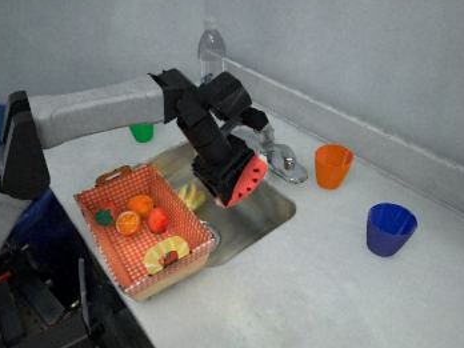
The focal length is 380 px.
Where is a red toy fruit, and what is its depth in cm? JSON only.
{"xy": [155, 224], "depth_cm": 76.4}
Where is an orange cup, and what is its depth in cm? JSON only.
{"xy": [339, 156], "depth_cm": 83.5}
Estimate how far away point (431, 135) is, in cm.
74.3
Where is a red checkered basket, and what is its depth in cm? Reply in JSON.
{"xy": [136, 259], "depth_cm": 74.2}
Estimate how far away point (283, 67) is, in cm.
99.2
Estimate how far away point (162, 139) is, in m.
1.049
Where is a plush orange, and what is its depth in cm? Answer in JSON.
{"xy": [131, 227], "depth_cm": 76.4}
